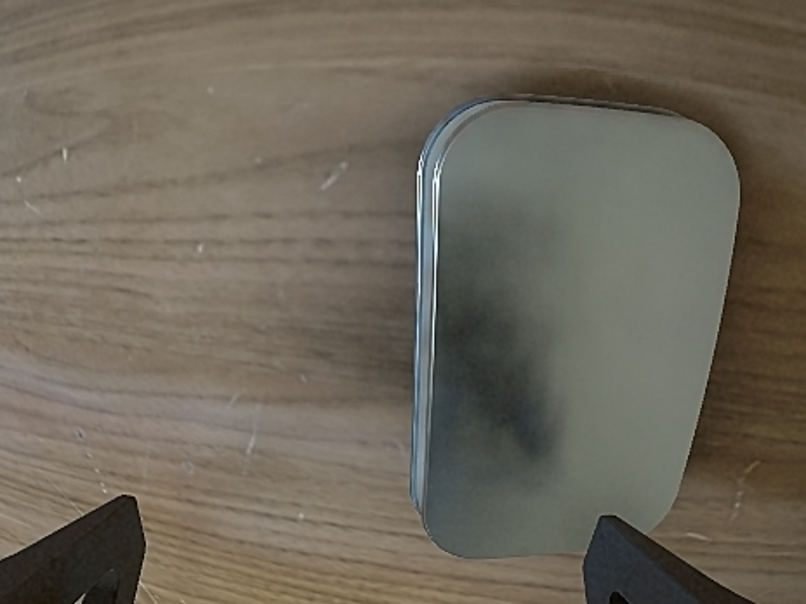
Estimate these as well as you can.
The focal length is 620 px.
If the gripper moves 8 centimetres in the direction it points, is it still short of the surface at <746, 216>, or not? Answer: Nope.
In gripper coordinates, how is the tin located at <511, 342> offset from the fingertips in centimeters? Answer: right: 2.6 / up: 3.2 / forward: 1.7
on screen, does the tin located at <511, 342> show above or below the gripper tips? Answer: Above.
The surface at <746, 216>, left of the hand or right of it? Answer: right
